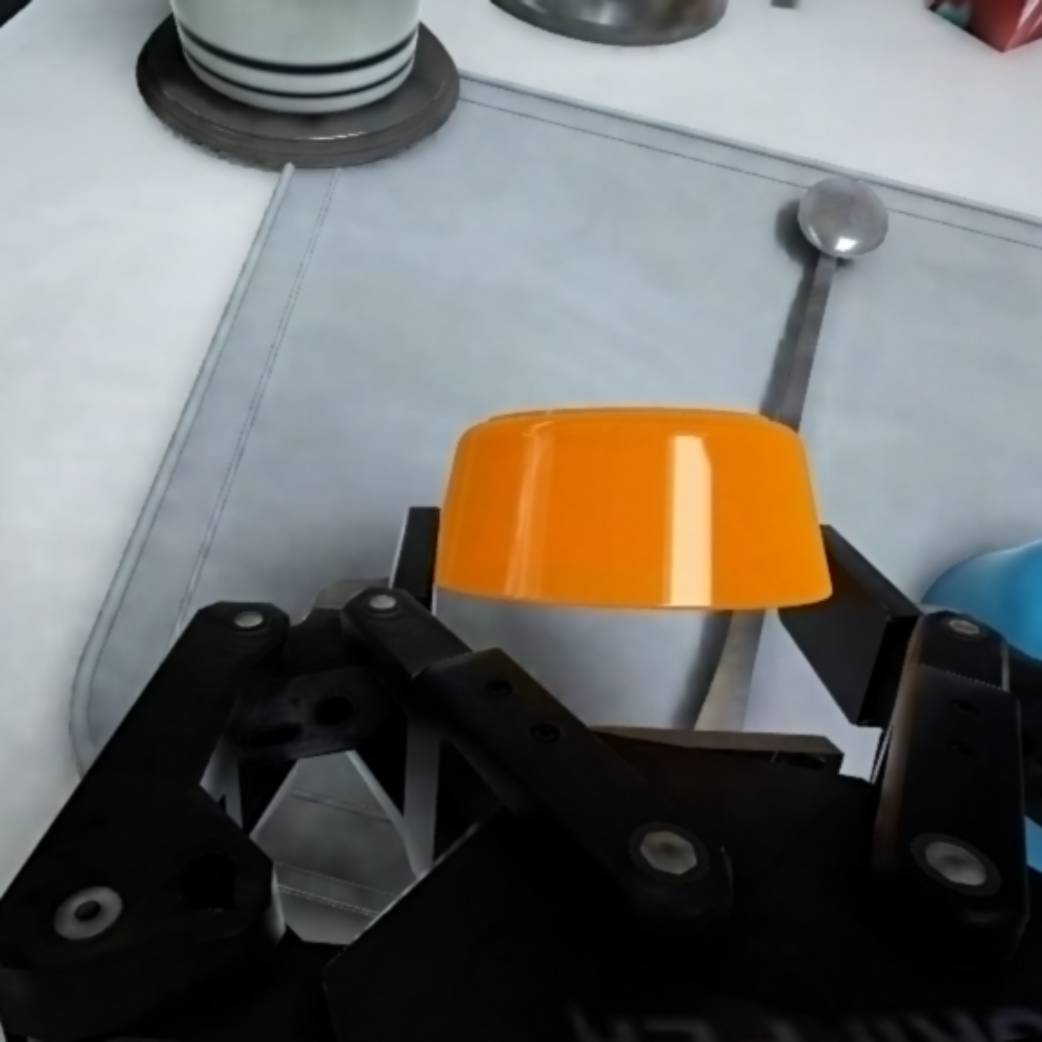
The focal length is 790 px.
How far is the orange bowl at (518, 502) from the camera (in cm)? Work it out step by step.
Physical size ≈ 6.2 cm
Opposite edges: (443, 508), (815, 508)
Size in pixels = 815 − 443 = 372 px
Distance = focal length × physical size / size in pixels = 790 × 6.2 / 372 = 13.2 cm
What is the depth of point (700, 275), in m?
0.33
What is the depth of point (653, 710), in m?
0.22
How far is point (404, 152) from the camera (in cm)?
34.6
